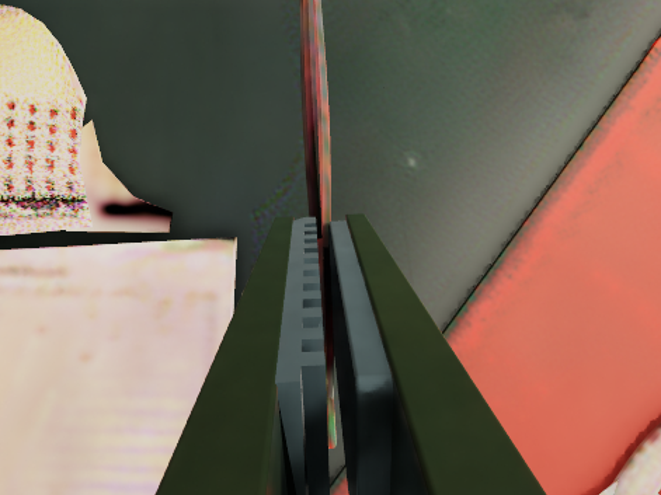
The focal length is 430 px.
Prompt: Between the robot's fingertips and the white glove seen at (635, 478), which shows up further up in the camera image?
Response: the robot's fingertips

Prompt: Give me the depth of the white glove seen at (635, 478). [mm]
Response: 181

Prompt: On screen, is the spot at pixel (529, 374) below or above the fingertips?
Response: below

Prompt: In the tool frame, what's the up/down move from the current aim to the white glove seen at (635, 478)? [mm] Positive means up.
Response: -121

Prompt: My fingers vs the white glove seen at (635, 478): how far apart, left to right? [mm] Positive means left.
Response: -135

